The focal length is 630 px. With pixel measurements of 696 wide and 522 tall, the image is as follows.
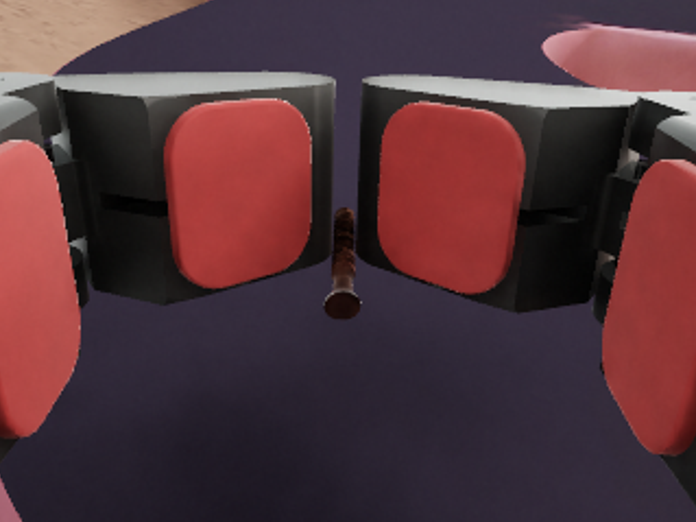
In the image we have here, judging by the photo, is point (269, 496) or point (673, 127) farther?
point (269, 496)

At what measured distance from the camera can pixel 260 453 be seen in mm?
149

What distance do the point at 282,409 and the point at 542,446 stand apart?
2.61 inches

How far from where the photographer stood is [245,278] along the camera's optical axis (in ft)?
0.40

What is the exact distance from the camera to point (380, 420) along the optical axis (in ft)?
0.52

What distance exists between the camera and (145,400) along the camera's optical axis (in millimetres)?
162

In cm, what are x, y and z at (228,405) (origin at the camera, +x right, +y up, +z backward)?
(-3.1, -3.8, -16.2)

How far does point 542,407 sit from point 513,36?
1.241 feet

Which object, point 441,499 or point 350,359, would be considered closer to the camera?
point 441,499

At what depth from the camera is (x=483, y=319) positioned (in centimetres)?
19.5

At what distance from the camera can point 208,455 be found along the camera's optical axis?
148 mm

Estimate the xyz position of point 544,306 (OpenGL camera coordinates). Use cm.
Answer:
(3.8, -0.9, -12.0)

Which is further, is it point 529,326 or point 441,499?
point 529,326

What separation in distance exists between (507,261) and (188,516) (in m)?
0.09

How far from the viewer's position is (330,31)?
46.8 cm

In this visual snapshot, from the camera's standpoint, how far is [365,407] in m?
0.16
